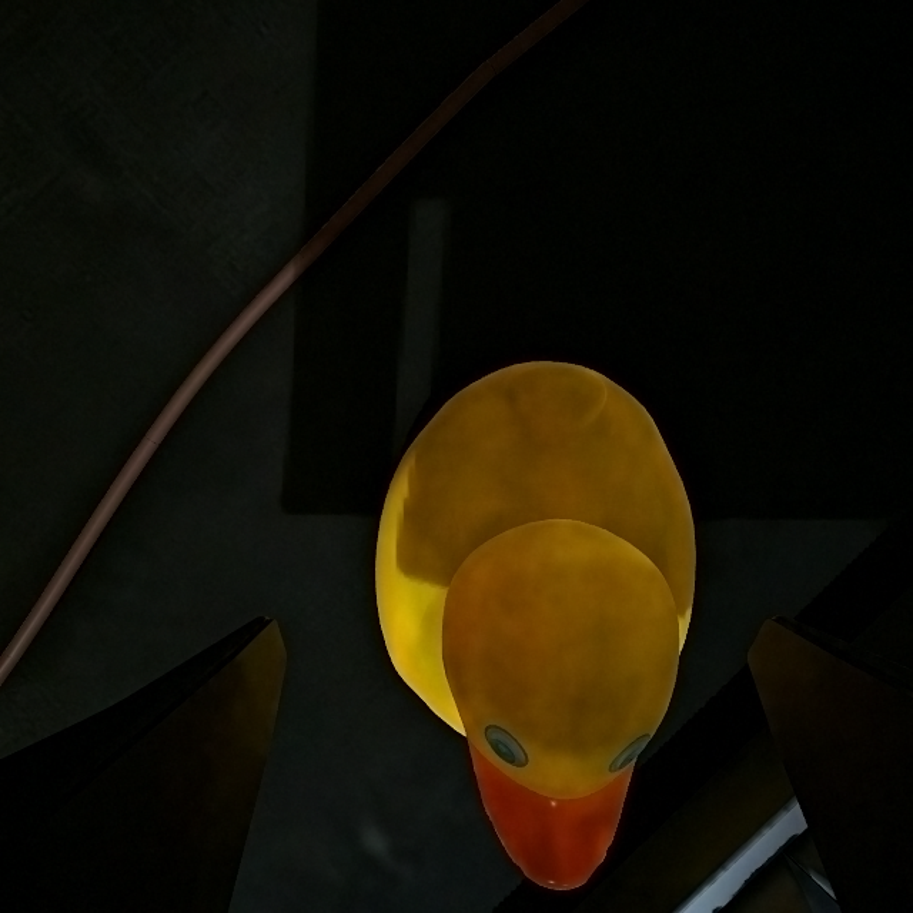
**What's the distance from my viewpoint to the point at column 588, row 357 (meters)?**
0.149 m

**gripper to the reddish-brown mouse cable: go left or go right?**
Left

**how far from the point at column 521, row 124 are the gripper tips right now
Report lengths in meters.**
0.103 m

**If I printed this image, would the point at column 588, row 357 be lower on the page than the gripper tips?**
No

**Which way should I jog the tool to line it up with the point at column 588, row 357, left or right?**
Right

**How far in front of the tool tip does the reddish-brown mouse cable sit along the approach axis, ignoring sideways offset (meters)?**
0.036 m

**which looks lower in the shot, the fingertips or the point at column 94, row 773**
The point at column 94, row 773

